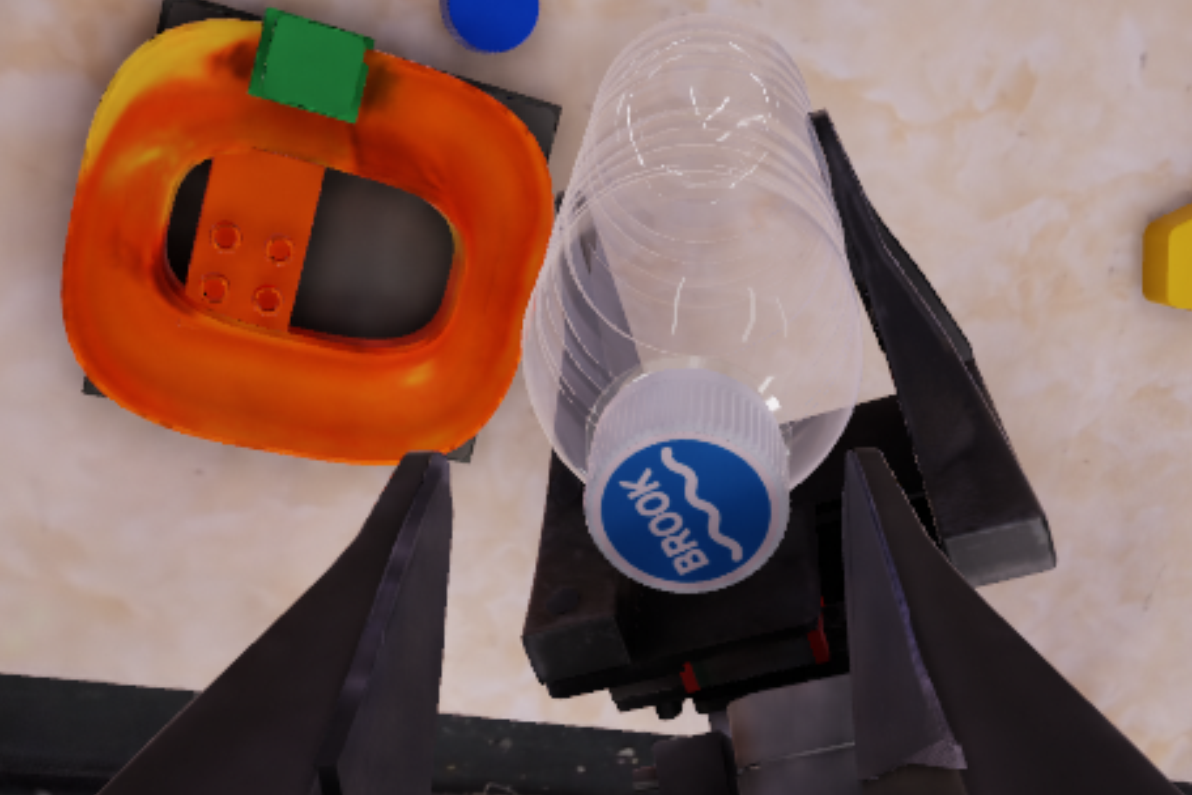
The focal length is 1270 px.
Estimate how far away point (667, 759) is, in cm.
22.1
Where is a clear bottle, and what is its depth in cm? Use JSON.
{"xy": [686, 118], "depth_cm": 25.6}
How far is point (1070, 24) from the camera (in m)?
0.485
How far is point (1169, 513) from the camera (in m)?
0.560
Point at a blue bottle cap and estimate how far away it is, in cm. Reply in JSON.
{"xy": [505, 3], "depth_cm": 40.4}
